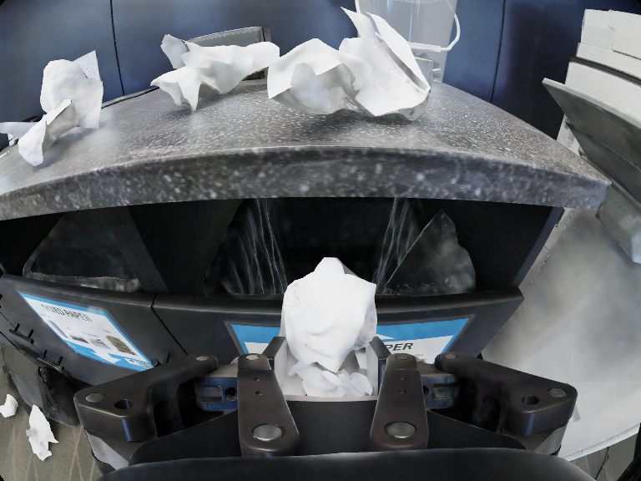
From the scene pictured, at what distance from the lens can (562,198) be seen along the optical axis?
6.42 inches

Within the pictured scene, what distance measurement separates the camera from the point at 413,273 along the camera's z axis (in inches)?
13.58

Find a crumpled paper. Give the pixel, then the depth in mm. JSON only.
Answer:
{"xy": [386, 77], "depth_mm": 173}

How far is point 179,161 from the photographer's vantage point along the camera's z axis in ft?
0.49

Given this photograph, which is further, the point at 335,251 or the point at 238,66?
the point at 335,251

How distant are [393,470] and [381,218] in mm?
680

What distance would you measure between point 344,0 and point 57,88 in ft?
2.13

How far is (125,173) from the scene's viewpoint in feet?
0.49

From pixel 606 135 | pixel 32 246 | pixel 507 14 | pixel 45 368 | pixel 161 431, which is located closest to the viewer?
pixel 161 431

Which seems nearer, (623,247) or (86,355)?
(623,247)

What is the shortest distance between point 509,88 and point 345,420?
0.96m

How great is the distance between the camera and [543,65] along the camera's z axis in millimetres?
542

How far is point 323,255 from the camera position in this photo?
75.2 centimetres

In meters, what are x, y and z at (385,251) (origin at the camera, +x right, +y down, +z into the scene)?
(0.159, 0.028, 0.660)

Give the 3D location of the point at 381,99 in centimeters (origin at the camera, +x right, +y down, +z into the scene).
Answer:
(4.4, -10.2, 17.7)

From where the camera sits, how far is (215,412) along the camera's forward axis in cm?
8.6

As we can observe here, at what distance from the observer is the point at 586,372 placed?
1.163 feet

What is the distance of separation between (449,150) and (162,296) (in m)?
0.32
